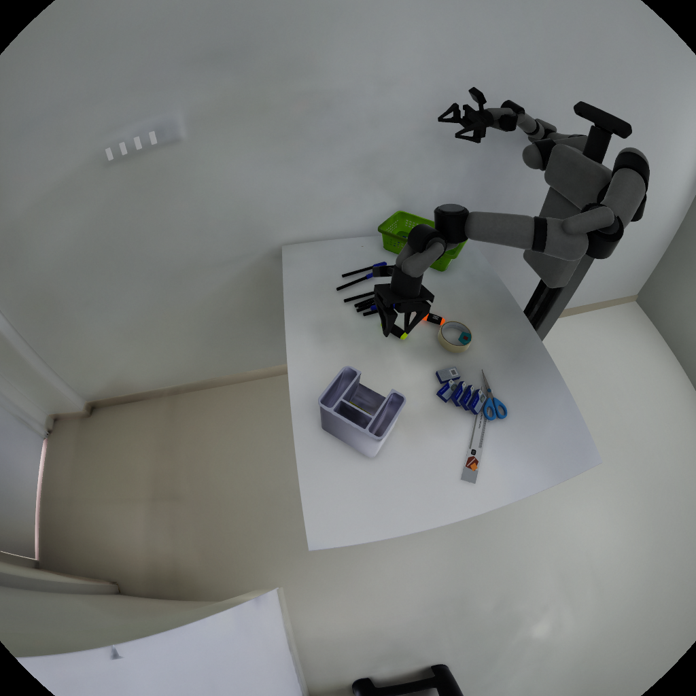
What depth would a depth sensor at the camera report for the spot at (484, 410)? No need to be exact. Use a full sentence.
Relative to the camera, the spot at (484, 410) sits at a depth of 64 centimeters.

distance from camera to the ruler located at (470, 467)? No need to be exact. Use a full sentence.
The camera depth at the ruler located at (470, 467) is 57 centimeters.

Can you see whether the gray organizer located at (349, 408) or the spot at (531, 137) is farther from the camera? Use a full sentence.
Of the gray organizer located at (349, 408) and the spot at (531, 137), the one farther from the camera is the spot at (531, 137).

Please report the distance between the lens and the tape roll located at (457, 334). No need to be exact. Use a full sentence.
Looking through the camera, the tape roll located at (457, 334) is about 75 centimeters away.

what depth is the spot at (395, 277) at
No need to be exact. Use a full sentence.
From where the picture was taken, the spot at (395, 277) is about 55 centimeters away.

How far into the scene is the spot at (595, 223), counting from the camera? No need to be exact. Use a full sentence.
The camera depth at the spot at (595, 223) is 37 centimeters.

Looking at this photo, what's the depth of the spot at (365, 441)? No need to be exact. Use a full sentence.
Relative to the camera, the spot at (365, 441) sits at a depth of 55 centimeters.

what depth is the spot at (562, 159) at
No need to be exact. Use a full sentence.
Seen from the camera, the spot at (562, 159) lies at a depth of 58 centimeters.

